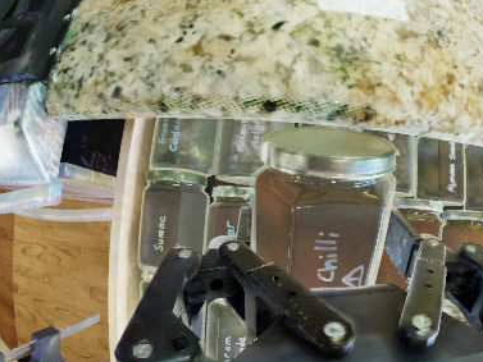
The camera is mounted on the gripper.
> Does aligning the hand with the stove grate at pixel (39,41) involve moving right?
No
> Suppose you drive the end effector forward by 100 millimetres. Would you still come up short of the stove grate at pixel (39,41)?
No
